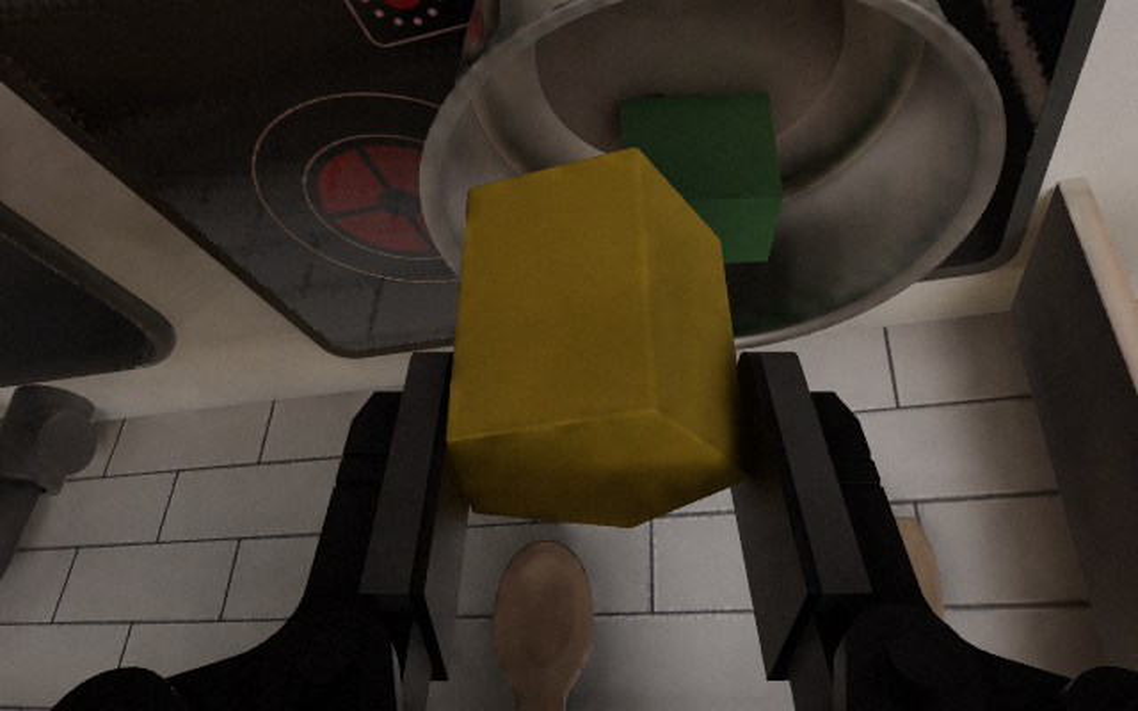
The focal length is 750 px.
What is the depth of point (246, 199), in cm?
24.6
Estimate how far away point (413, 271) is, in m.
0.279
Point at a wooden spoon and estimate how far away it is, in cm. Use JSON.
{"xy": [532, 617], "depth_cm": 26.6}
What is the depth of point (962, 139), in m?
0.158
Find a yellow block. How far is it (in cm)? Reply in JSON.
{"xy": [642, 372], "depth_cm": 8.4}
